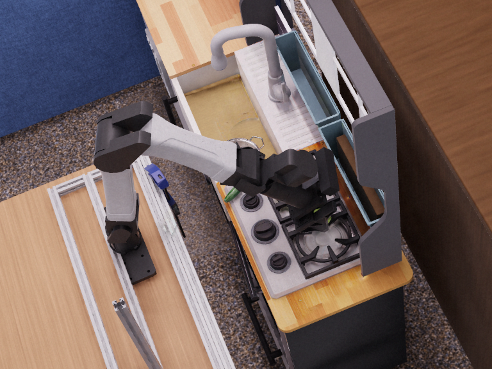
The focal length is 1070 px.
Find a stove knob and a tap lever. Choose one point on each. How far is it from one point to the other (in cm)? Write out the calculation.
Stove knob: pixel (264, 234), depth ≈ 218.9 cm
Tap lever: pixel (279, 93), depth ≈ 233.2 cm
Gap in the image plane ≈ 30.4 cm
Depth gap = 233.2 − 218.9 = 14.3 cm
Total distance = √(gap in the image plane² + depth gap²) = √(30.4² + 14.3²) = 33.6 cm
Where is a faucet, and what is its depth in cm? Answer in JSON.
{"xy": [220, 64], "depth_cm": 226.9}
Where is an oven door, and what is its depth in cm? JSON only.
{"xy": [237, 242], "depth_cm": 228.0}
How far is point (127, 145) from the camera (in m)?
1.857
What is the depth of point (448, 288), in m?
2.476
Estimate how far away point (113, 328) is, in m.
2.156
